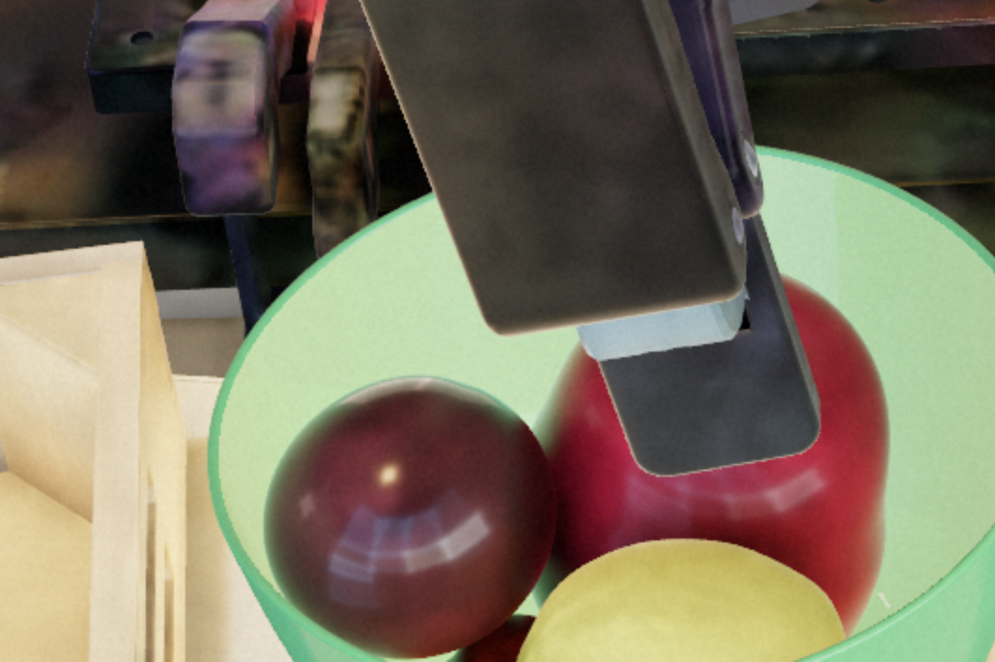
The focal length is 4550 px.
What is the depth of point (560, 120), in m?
0.454
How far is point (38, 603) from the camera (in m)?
0.913
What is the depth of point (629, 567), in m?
0.796
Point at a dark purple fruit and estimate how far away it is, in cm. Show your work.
Location: (401, 520)
Edge pixels: (295, 436), (530, 592)
Size in pixels = √((530 - 295)² + (592 - 436)²) = 282 px
Actual size ≈ 5.2 cm
Distance = focal length · actual size / size in pixels = 4550 · 5.2 / 282 = 83.9 cm
